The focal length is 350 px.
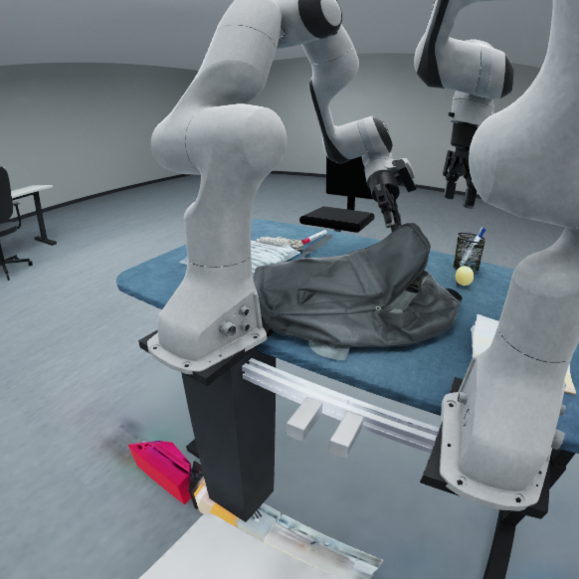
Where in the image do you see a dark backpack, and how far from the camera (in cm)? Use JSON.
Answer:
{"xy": [340, 302], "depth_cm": 63.4}

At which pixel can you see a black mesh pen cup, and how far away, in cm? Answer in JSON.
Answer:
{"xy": [482, 241], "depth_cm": 89.6}

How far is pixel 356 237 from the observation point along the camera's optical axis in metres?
1.182

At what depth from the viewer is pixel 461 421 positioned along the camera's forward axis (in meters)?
0.399

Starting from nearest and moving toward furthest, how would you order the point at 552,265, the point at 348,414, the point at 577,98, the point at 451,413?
the point at 577,98 < the point at 552,265 < the point at 451,413 < the point at 348,414

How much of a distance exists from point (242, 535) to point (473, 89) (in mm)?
1110

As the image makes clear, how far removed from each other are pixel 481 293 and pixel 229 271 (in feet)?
2.090

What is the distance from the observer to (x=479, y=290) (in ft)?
2.645

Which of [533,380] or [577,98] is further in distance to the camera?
[533,380]

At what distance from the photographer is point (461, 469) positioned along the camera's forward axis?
33.2cm

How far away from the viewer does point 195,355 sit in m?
0.519

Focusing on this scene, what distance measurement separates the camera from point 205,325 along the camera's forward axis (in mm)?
518

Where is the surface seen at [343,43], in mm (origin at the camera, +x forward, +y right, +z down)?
(603, 130, -521)

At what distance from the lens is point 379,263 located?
2.417 ft

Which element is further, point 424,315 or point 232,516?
point 232,516

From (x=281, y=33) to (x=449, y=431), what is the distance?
0.695m

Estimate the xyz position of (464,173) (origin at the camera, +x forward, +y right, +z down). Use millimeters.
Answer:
(591, 345, -220)

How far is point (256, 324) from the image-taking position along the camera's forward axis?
0.609 metres

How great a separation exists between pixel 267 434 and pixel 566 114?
804mm
